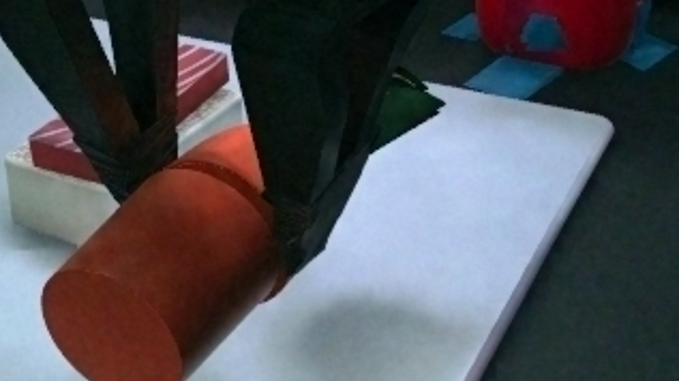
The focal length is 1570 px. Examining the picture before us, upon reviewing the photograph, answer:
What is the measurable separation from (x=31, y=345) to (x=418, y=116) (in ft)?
0.399

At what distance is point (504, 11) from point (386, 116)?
171mm

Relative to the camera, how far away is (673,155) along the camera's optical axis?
1.746 ft

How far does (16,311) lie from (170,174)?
0.348 feet

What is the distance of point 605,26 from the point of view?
574 mm

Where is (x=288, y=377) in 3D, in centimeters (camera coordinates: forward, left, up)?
(41.3, 1.4, -4.9)

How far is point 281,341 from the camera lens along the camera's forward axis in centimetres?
42.7

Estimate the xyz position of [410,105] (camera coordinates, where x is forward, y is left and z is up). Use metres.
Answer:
(0.426, -0.019, 0.023)

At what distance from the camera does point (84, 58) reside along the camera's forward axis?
33.8cm

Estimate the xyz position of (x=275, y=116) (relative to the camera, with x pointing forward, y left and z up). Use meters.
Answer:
(0.313, 0.013, 0.015)

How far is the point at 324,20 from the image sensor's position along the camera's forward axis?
29.6cm

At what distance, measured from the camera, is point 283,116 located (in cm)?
31.1

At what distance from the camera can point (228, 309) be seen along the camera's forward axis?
1.114 ft

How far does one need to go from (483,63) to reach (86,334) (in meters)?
0.287

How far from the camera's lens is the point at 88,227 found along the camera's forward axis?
0.460 meters

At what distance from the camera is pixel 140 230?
0.336 meters

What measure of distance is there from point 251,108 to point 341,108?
1.8cm
